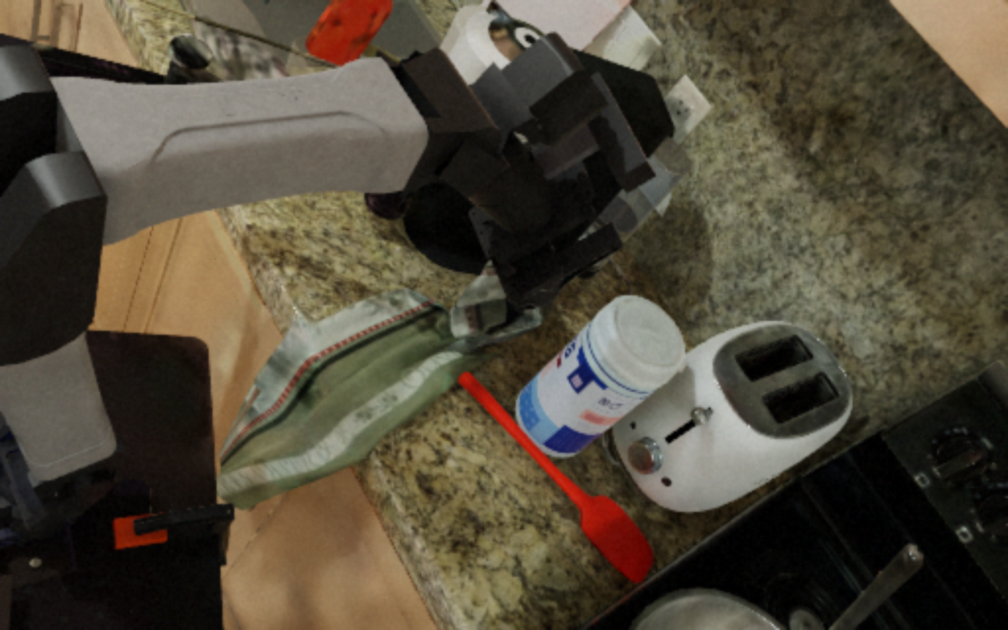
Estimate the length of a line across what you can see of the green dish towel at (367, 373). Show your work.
Actual size ≈ 15.5 cm
Edge pixels: (324, 318), (405, 421)
Size in the image = √((405 − 324)² + (421 − 318)²) = 131 px
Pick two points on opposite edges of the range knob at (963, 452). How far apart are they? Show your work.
Actual size ≈ 4.9 cm
Edge pixels: (963, 437), (963, 479)
Size in the image = 479 − 437 = 42 px
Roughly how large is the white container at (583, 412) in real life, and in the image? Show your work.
Actual size ≈ 22.8 cm
Edge pixels: (524, 432), (671, 317)
Size in the image = √((671 − 524)² + (432 − 317)²) = 187 px
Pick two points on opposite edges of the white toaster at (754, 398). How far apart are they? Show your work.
Actual size ≈ 31.8 cm
Edge pixels: (630, 482), (828, 350)
Size in the image = √((828 − 630)² + (482 − 350)²) = 238 px
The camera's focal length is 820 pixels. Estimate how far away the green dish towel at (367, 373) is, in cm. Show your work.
Depth = focal length × actual size ÷ size in the image = 820 × 15.5 ÷ 131 = 97.0 cm
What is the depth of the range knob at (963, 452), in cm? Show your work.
Depth = focal length × actual size ÷ size in the image = 820 × 4.9 ÷ 42 = 95.7 cm
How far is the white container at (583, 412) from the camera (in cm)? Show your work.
Depth = focal length × actual size ÷ size in the image = 820 × 22.8 ÷ 187 = 100.0 cm
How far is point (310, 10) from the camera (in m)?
1.559
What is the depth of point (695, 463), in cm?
95.2
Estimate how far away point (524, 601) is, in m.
0.876
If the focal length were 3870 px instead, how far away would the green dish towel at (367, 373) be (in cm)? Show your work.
Depth = focal length × actual size ÷ size in the image = 3870 × 15.5 ÷ 131 = 457.9 cm
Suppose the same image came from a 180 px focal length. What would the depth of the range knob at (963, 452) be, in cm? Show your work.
Depth = focal length × actual size ÷ size in the image = 180 × 4.9 ÷ 42 = 21.0 cm
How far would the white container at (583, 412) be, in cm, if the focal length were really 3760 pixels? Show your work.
Depth = focal length × actual size ÷ size in the image = 3760 × 22.8 ÷ 187 = 458.4 cm
